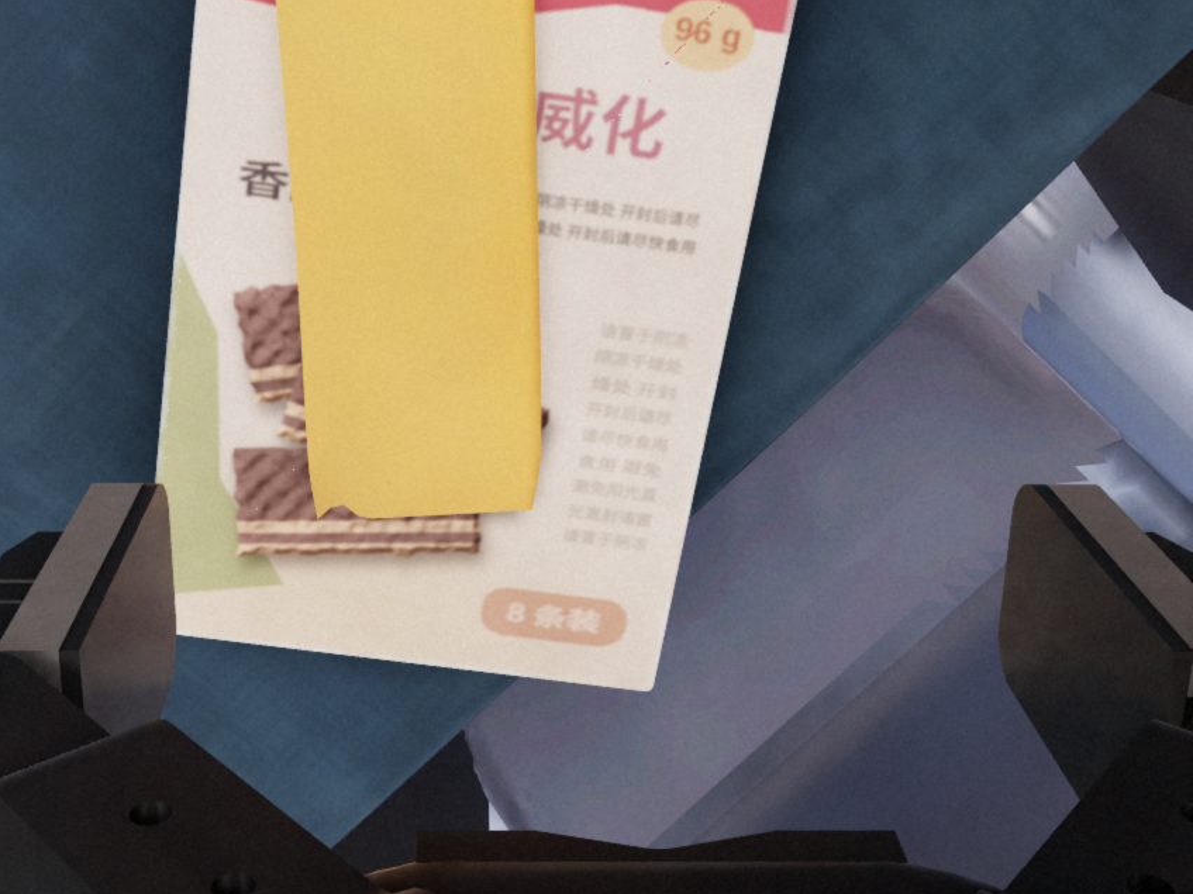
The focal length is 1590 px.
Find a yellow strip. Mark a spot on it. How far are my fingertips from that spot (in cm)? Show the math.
Where the fingertips would meet: pixel (585, 544), depth ≈ 16.8 cm
Yellow strip: pixel (416, 90), depth ≈ 27.4 cm
Forward = object depth - fingertip depth = 27.4 - 16.8 = 10.6 cm
Right of the fingertips ≈ -2.2 cm
Down from the fingertips ≈ -6.6 cm
Total distance = √(forward² + right² + down²) = √(10.6² + (-2.2)² + (-6.6)²) = 12.7 cm
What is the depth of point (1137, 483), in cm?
49.1
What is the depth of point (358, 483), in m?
0.30
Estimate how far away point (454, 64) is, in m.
0.27
